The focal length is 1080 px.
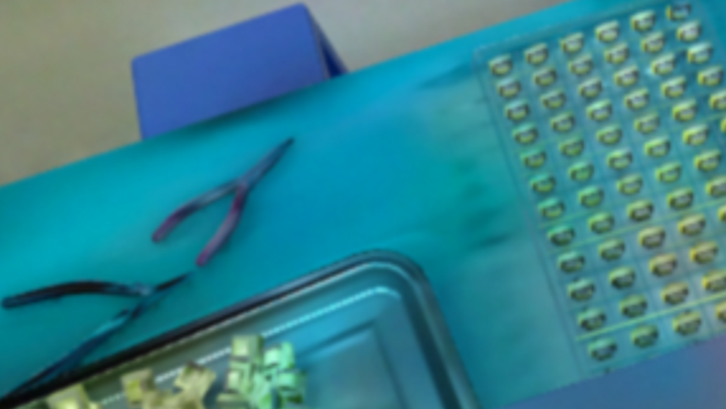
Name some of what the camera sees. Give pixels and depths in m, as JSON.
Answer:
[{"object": "dark handled pliers", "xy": [102, 331], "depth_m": 0.855}, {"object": "purple handled pliers", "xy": [244, 184], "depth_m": 0.890}]

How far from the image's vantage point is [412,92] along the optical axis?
2.973 ft

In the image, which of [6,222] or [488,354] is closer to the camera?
[488,354]

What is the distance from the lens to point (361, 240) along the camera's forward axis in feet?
2.796

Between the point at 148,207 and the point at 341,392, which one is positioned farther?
the point at 148,207

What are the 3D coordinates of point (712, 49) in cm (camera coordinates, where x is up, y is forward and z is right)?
(12.3, 83.7, 27.8)

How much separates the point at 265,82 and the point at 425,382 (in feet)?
1.924

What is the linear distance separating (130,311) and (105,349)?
34mm

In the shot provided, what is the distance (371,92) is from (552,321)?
25.6 centimetres

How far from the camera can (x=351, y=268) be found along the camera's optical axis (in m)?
0.819

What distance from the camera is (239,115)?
0.934 metres

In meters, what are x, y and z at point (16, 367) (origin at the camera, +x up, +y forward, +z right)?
(-0.125, 0.868, -0.269)

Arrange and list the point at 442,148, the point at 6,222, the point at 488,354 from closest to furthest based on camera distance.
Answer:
the point at 488,354 → the point at 442,148 → the point at 6,222

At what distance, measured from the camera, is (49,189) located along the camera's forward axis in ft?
3.088

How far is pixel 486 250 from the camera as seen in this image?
2.706 feet

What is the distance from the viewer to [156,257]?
886 millimetres

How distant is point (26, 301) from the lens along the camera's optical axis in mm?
885

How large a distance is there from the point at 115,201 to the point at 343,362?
0.254m
